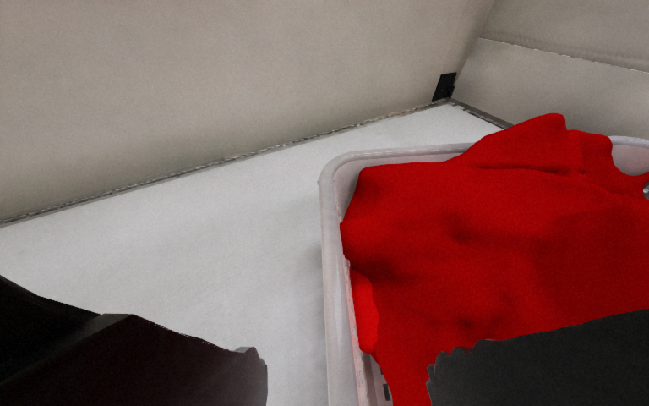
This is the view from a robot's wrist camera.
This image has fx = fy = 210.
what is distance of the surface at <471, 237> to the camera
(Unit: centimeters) 14.3 centimeters
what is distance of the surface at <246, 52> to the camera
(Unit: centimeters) 31.4 centimeters
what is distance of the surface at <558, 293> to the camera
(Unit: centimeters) 11.8 centimeters
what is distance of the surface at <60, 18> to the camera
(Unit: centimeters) 22.0 centimeters
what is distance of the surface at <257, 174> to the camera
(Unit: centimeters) 35.7 centimeters
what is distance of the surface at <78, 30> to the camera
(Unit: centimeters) 23.0 centimeters
